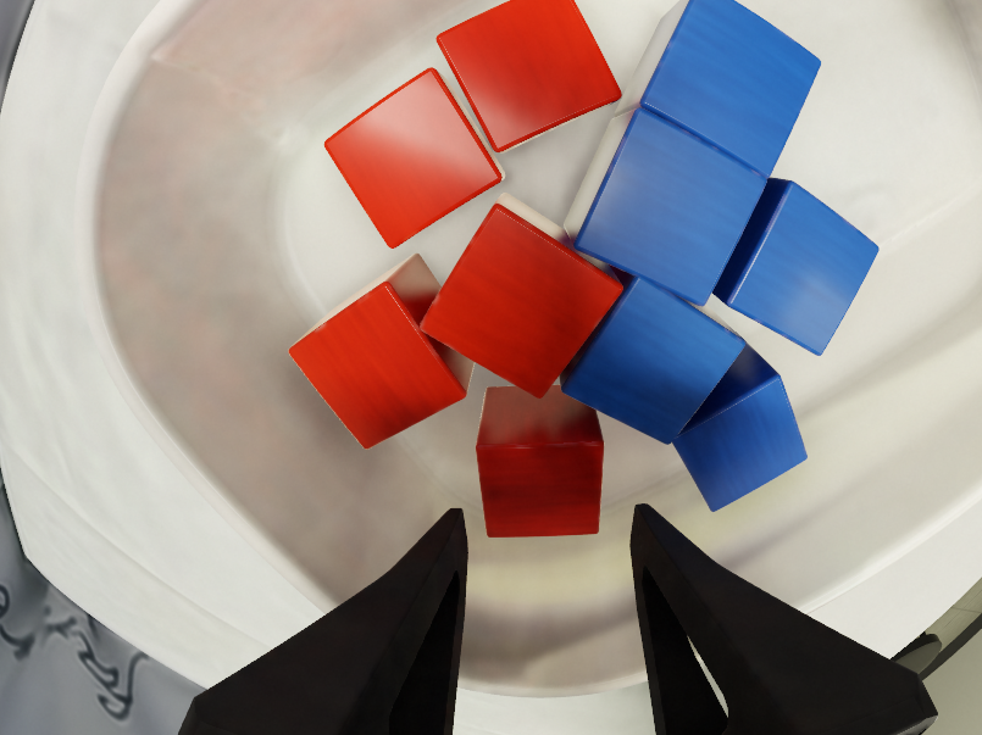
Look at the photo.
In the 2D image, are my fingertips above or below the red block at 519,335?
below
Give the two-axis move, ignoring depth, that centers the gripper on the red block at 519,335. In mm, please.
7 left and 44 up
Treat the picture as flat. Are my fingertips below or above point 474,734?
above
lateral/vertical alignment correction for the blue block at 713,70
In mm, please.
31 right and 100 up
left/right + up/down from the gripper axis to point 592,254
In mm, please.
8 right and 61 up
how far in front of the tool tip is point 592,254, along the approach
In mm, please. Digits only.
11
